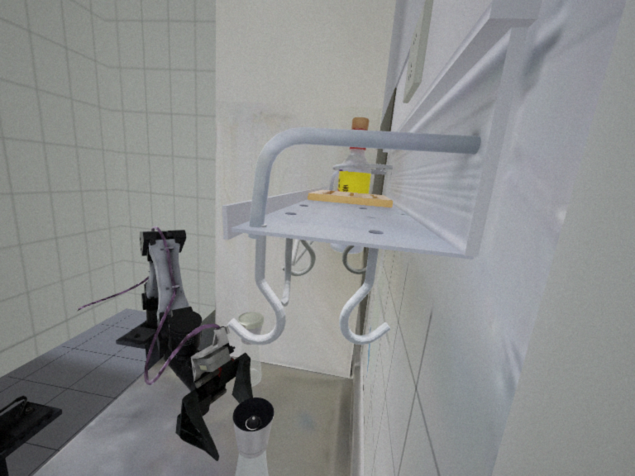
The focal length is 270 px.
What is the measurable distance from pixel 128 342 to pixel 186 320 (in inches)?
18.74

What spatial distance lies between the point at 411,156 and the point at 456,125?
14.1cm

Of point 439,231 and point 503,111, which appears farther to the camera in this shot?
point 439,231

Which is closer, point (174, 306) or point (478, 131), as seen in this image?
point (478, 131)

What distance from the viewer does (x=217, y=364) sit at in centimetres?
45.3

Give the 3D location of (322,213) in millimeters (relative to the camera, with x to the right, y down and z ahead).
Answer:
(5, -21, 235)

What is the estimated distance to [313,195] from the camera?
0.350 metres

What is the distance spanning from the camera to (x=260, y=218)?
151mm

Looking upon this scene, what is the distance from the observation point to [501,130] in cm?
11.6

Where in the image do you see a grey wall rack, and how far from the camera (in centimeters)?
(436, 201), 18.3 centimeters

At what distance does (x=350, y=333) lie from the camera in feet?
0.579

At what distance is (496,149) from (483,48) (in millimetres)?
50

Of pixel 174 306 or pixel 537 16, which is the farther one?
pixel 174 306

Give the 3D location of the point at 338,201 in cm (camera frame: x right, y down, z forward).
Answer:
(2.7, -4.7, 34.7)

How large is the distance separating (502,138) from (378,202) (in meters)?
0.225

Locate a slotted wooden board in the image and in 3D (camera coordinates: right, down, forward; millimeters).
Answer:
(339, 197), at (28, -51, 346)

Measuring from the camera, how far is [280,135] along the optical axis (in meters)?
0.138

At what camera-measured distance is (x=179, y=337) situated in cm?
49.4

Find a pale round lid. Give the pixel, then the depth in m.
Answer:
[257, 321], 0.671 m

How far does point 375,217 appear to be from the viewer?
0.779 feet
